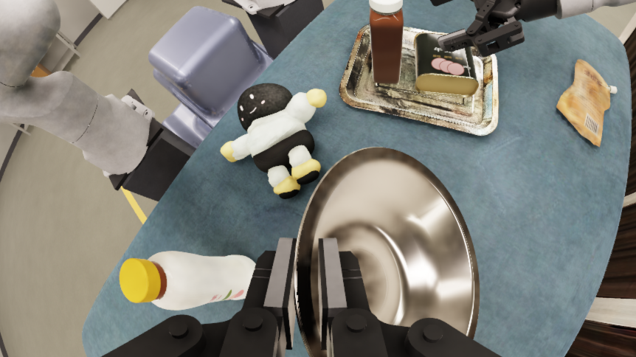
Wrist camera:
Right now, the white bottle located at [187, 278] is 17.1 cm from the gripper tips.
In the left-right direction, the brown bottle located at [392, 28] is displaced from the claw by 10.0 cm to the right.
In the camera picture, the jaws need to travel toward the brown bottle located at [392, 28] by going up.
